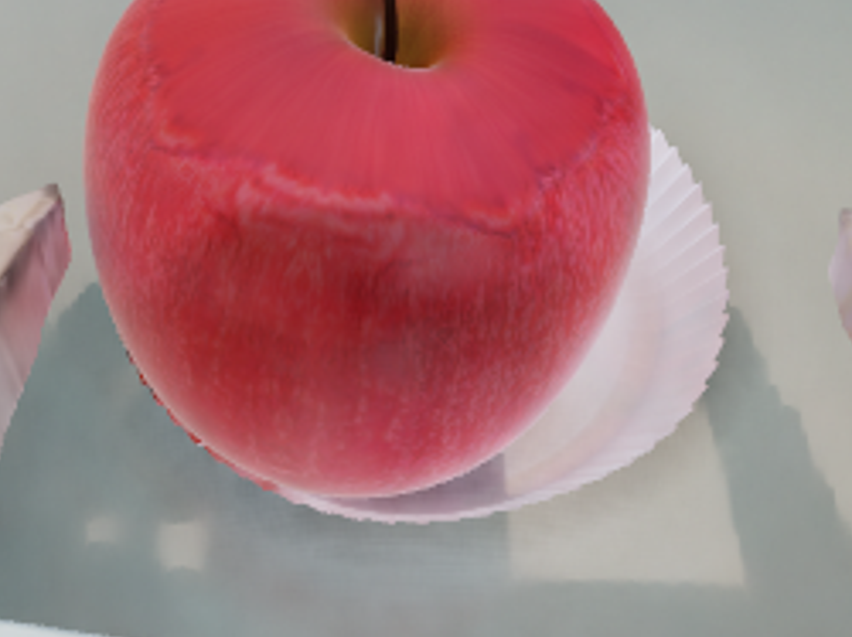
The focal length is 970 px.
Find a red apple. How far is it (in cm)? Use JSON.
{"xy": [451, 172], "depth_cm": 10.4}
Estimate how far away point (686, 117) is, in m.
0.207
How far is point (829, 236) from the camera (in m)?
0.186
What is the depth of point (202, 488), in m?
0.156
